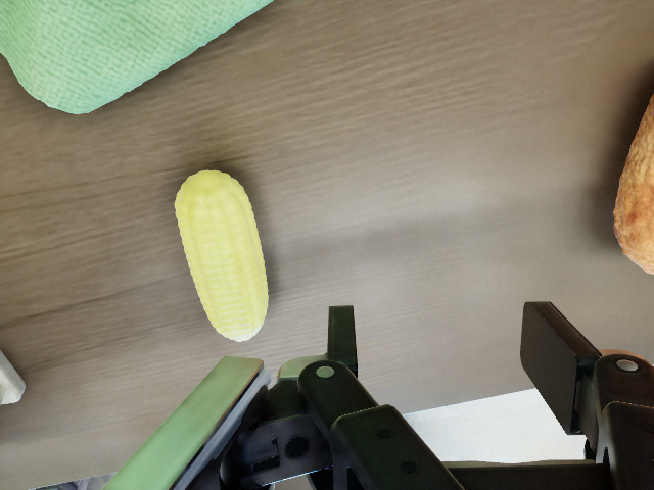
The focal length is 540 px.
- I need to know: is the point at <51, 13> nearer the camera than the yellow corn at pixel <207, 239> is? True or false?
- True
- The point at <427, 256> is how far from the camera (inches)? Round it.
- It's 11 inches away.
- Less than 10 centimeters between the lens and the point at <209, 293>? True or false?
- False
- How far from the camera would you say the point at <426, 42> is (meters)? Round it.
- That's 0.21 meters.
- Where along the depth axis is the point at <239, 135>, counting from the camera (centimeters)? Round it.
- About 22 centimeters from the camera.
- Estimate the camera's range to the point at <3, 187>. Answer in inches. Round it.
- The camera is 9 inches from the point at <3, 187>.
